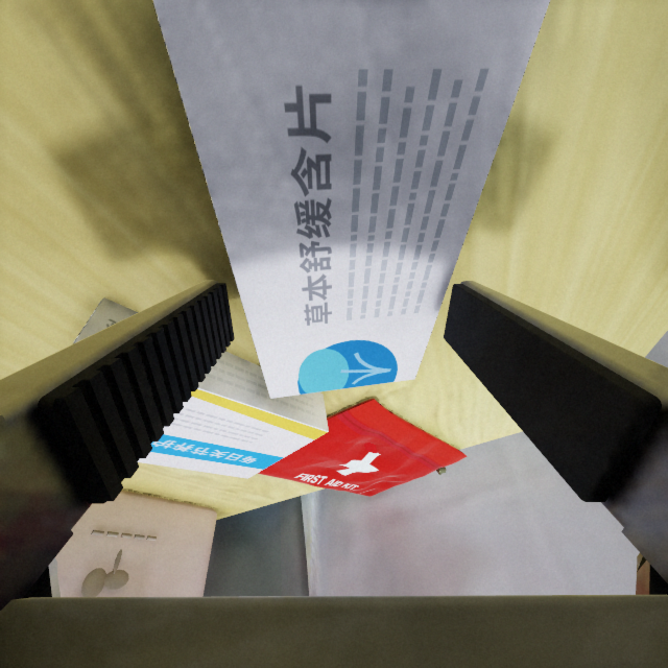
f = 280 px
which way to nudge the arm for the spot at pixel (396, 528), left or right Right, as far as I can tell.
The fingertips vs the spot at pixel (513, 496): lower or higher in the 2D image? In the 2D image, the fingertips appear higher than the spot at pixel (513, 496).
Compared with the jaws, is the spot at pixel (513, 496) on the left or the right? The answer is right.
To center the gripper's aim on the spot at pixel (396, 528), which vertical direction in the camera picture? Down.
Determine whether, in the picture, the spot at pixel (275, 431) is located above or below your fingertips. The spot at pixel (275, 431) appears below the fingertips in the picture.
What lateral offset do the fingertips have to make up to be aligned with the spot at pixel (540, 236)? Something like 87 millimeters to the right.
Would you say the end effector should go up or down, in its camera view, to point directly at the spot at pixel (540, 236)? Go up to aim at the spot at pixel (540, 236).
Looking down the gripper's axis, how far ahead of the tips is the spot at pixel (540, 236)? Still 22 millimeters.
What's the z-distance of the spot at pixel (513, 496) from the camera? It's 335 millimeters away.
